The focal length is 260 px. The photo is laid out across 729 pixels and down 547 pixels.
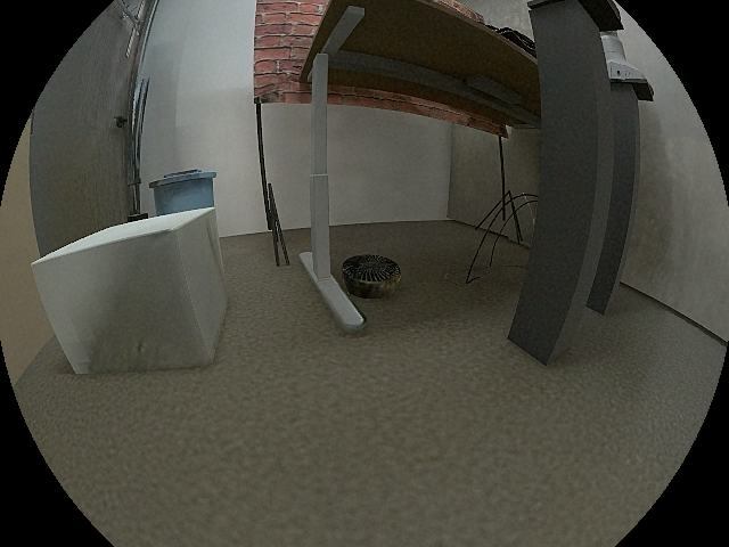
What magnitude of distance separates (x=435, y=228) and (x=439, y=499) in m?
1.879

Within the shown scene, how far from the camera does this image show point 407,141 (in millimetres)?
1940

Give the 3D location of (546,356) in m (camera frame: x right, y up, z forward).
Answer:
(0.433, -0.197, 0.478)

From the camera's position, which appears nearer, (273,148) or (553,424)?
(553,424)

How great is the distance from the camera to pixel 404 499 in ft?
0.825

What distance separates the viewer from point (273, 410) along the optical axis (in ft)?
1.310

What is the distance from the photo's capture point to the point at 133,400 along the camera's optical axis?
0.337 m

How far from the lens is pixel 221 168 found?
1508 mm

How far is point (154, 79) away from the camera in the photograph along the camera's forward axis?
3.322 feet

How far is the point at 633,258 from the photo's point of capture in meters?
0.798

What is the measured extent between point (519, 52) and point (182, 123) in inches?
77.80

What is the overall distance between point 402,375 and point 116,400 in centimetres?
65.2

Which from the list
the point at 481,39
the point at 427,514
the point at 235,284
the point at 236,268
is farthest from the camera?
the point at 236,268

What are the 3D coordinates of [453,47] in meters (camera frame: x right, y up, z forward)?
(0.282, 0.714, 0.546)

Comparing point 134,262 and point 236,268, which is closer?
point 134,262

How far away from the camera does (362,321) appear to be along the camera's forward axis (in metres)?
0.635

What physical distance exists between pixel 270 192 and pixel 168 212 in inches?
19.20
